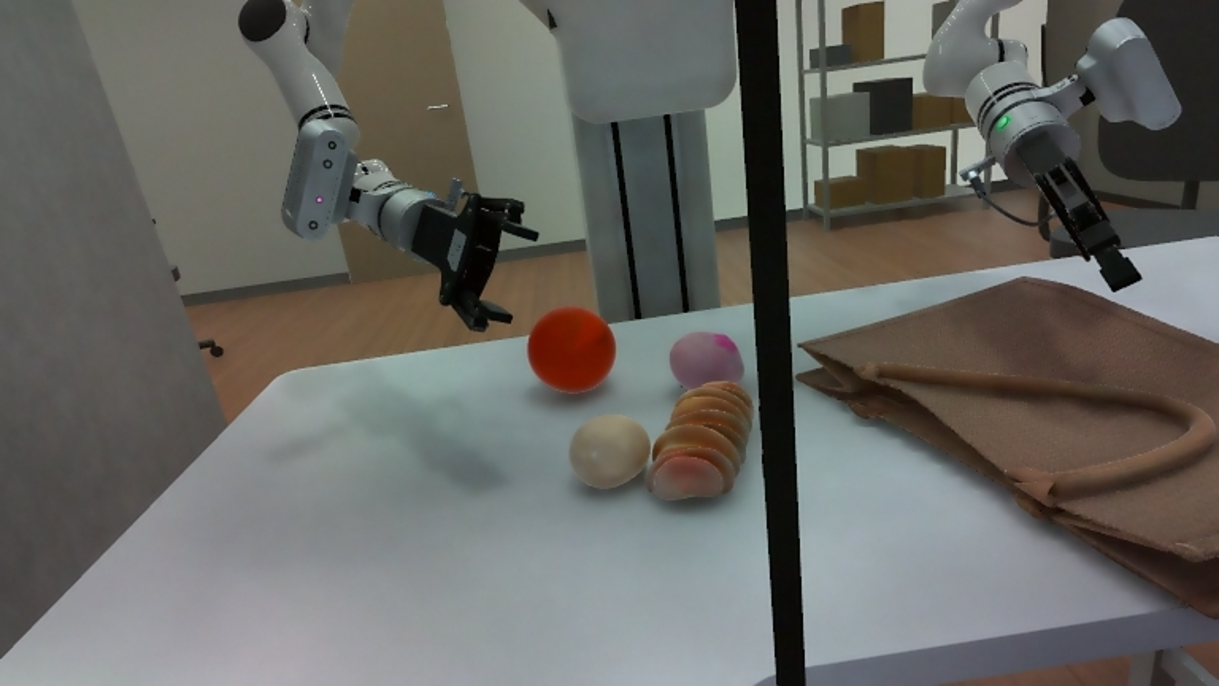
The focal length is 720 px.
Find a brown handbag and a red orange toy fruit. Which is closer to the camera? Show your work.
Brown handbag: at (1069, 427), depth ≈ 49.8 cm
Red orange toy fruit: at (576, 364), depth ≈ 66.2 cm
Depths: 49.8 < 66.2
Closer to the camera: brown handbag
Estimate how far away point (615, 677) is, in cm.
35.9
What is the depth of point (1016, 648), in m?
0.355
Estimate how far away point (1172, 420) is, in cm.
48.9
